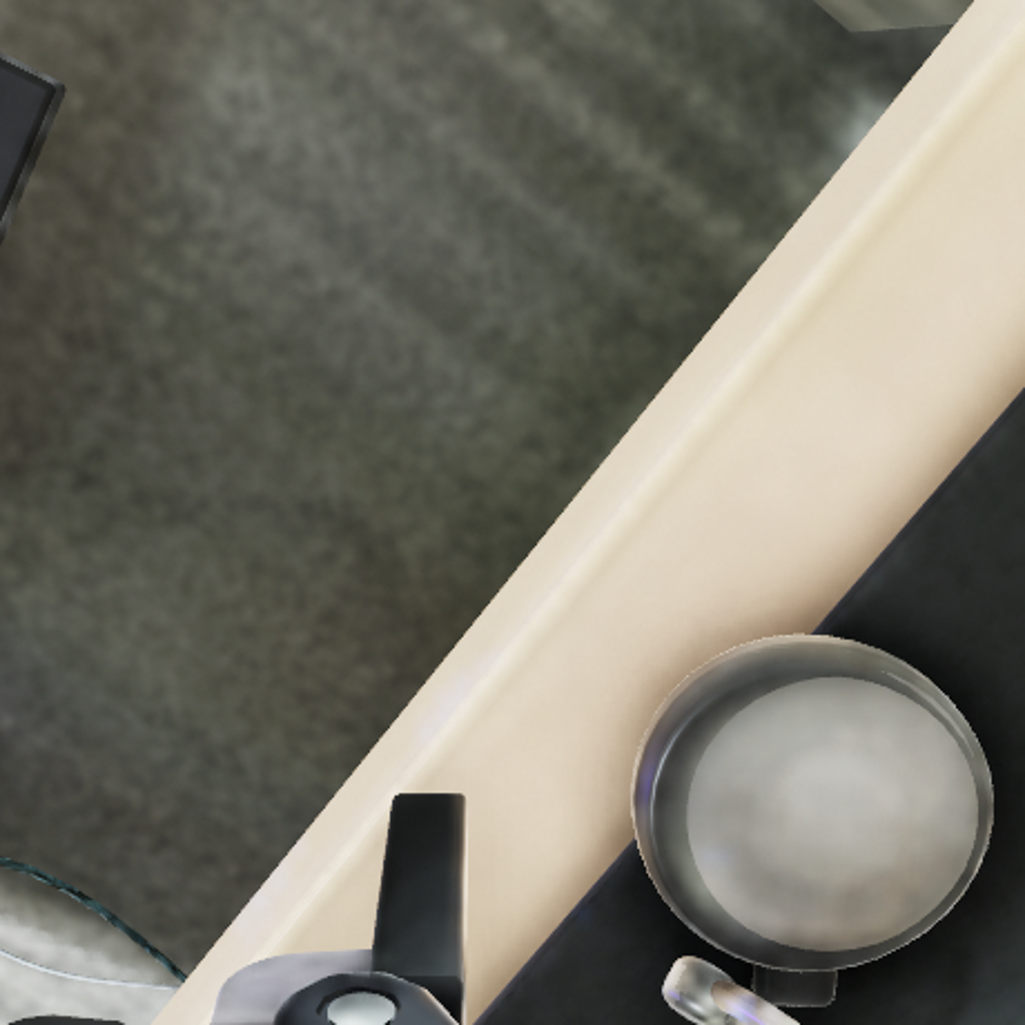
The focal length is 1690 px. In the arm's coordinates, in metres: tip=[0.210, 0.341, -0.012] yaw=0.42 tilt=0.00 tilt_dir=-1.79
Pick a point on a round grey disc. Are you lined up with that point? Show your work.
Round grey disc: at (776, 863)
Spot straight below the gripper: (777, 833)
Gap right in the image ≈ 0.001 m
Gap up in the image ≈ -0.004 m
Image right, in the arm's axes = (cos(yaw), sin(yaw)) = (cos(0.42), sin(0.42)) = (0.913, 0.408)
Image up, in the arm's axes = (-sin(yaw), cos(yaw)) = (-0.408, 0.913)
Move = gap right * image right + gap up * image up = 0.001 * (0.913, 0.408) + (-0.004) * (-0.408, 0.913) = (0.003, -0.003) m
Target = tip + move = (0.210, 0.341) + (0.003, -0.003) = (0.213, 0.338) m
Distance to move = sqrt(0.003^2 + (-0.003)^2) = 0.004 m
Lined up (within 0.02 m)? 0.004 < 0.02, so yes
